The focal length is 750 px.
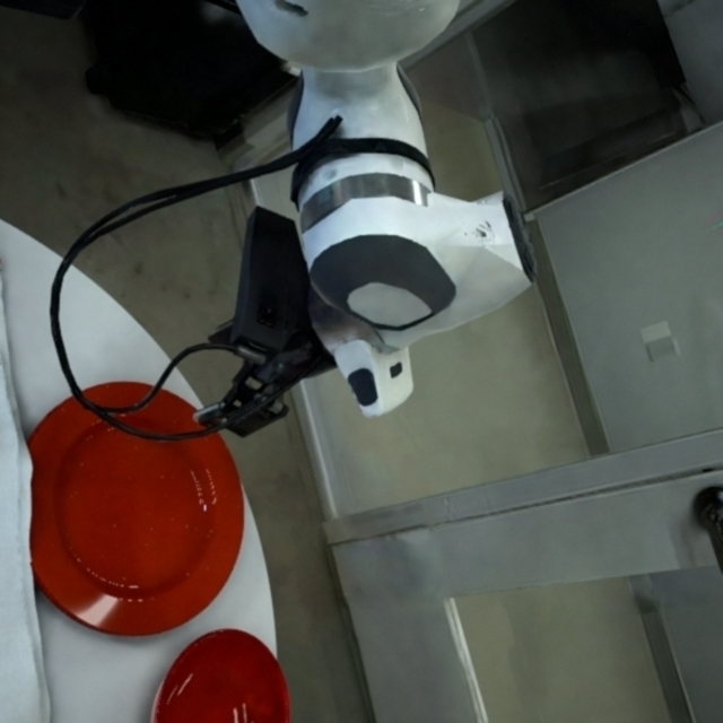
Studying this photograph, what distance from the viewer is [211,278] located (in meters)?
1.99

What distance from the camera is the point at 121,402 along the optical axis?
2.564ft

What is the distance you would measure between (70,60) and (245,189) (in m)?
0.54

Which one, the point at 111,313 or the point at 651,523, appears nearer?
the point at 111,313

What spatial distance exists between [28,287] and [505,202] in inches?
19.96

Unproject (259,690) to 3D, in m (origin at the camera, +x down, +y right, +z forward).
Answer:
(0.350, -0.109, 0.801)

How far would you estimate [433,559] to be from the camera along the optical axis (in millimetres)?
1775

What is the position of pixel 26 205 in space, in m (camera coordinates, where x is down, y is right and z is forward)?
(-0.341, -0.731, 1.643)

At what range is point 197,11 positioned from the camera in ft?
5.20

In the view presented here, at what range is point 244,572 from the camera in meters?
0.87

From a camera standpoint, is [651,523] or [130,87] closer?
[651,523]

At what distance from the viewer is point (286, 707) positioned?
789 millimetres

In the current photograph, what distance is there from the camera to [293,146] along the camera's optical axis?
1.806 ft

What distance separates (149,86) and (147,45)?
0.09m

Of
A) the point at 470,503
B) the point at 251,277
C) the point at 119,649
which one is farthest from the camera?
the point at 470,503

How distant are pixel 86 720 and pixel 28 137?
140.2 centimetres

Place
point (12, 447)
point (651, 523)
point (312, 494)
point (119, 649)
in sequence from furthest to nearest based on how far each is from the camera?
point (312, 494)
point (651, 523)
point (119, 649)
point (12, 447)

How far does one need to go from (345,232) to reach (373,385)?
6.52 inches

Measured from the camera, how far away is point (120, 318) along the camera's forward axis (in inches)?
33.34

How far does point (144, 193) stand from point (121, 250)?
192mm

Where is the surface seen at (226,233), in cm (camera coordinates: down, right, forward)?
(-35.5, -37.4, 208.4)

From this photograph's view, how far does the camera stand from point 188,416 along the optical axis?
32.97 inches

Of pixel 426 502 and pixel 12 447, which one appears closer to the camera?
pixel 12 447
